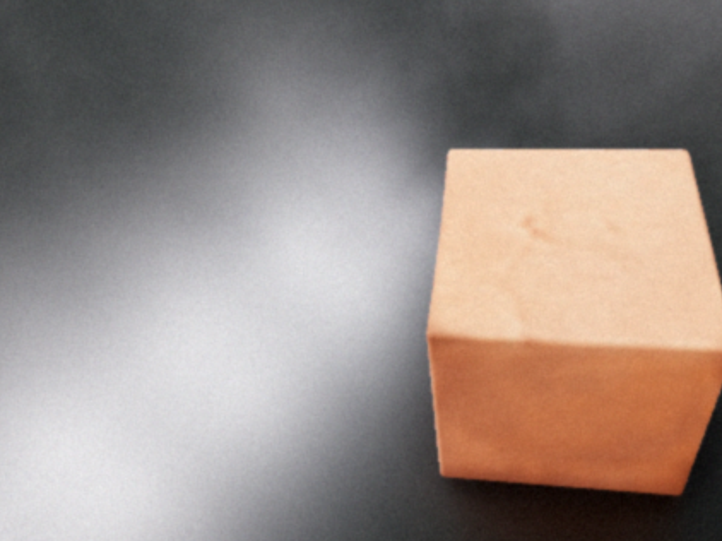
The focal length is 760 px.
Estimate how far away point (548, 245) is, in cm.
9.6
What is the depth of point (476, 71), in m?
0.19
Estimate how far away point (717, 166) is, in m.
0.15
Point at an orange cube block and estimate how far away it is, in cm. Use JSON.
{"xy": [574, 386], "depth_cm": 9.1}
